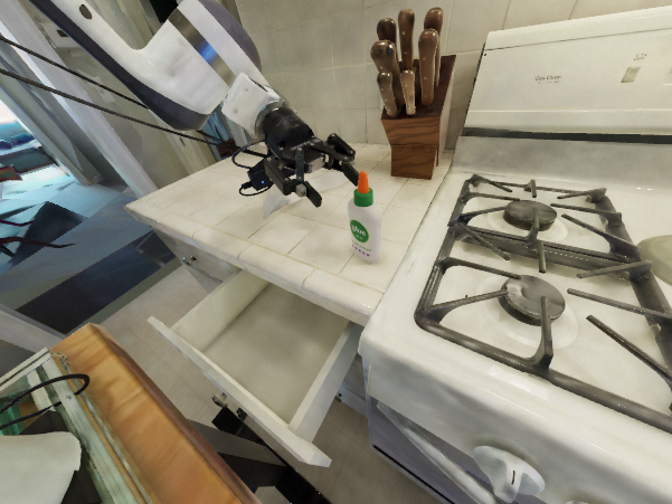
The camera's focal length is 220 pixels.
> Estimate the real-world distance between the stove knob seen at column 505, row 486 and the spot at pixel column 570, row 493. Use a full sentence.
Taking depth into account, the stove knob seen at column 505, row 486 and the spot at pixel column 570, row 493 are 6.0 cm apart.
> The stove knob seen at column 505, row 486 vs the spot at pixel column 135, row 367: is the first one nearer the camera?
yes
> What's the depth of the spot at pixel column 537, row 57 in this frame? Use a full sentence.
The distance from the camera to the spot at pixel column 537, row 57 is 39.7 cm.
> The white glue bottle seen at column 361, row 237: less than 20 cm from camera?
no
